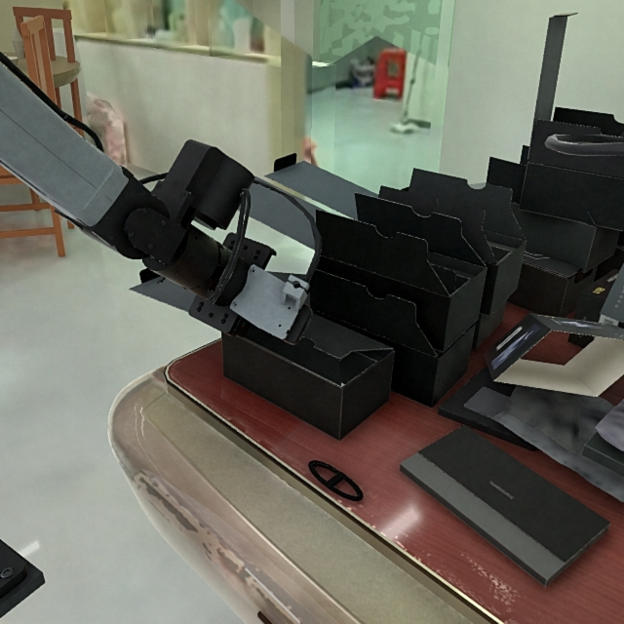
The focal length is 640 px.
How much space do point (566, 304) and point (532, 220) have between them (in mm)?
129

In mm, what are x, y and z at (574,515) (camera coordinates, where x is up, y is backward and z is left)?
(-183, -577, -236)

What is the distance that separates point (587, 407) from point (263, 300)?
0.369 metres

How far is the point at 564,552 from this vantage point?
0.540 meters

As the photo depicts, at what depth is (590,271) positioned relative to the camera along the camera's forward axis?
91.4 centimetres

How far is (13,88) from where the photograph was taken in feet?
1.430

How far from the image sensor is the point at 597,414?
2.240 ft

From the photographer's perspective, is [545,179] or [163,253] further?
[545,179]

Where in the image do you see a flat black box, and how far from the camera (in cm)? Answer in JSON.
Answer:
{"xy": [544, 551], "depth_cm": 54.2}

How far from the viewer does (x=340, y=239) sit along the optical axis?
723 millimetres

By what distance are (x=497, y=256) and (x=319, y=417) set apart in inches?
12.97

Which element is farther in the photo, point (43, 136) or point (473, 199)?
point (473, 199)

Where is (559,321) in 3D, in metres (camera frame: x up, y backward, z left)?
(-0.011, -0.745, -0.287)

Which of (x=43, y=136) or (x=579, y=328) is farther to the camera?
(x=579, y=328)

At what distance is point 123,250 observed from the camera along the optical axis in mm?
532

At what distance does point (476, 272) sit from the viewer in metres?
0.745

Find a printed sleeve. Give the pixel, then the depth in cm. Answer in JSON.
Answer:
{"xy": [578, 372], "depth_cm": 73.9}

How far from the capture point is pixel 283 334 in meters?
0.635

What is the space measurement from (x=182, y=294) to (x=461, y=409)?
1.208 ft
